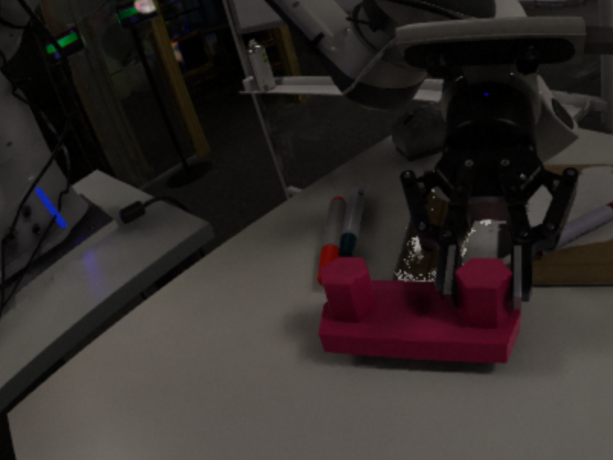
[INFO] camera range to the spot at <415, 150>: 552mm
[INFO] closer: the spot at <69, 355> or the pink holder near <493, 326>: the pink holder near <493, 326>
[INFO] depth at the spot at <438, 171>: 326mm
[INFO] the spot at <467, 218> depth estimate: 304mm
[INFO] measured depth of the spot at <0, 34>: 538mm
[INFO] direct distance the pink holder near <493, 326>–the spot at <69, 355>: 1940mm
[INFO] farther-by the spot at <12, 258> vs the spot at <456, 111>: 277mm
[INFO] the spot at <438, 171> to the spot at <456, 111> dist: 51mm
